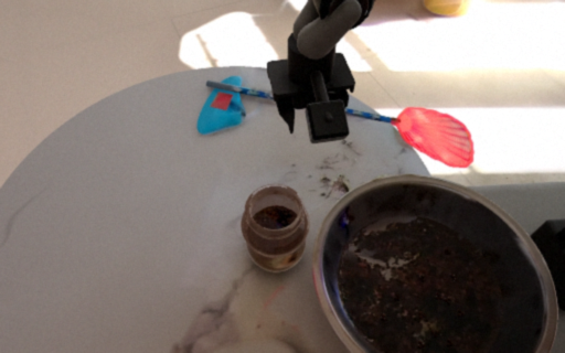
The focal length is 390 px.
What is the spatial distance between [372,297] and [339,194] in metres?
0.166

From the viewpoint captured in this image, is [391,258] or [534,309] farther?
[391,258]

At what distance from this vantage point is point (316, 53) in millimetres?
424

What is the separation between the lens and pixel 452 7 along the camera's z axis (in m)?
1.645

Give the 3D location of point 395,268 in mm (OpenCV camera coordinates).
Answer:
(150, 122, 511)

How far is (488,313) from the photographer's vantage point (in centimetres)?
47.7

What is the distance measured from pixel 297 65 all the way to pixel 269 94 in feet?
0.897

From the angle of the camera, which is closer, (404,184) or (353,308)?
(353,308)

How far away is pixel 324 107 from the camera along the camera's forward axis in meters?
0.424

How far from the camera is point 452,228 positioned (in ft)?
1.768

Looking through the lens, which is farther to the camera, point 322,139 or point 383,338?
point 383,338

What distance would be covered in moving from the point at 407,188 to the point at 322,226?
139 mm

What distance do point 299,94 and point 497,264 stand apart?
0.335m

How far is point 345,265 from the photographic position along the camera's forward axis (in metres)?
0.520

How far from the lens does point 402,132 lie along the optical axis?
2.186ft

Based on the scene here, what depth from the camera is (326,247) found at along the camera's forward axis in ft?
1.562

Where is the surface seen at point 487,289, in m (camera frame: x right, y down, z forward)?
(0.263, 0.145, 0.495)

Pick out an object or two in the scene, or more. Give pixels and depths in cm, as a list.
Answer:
- pink fly swatter (432,125): 70.2 cm
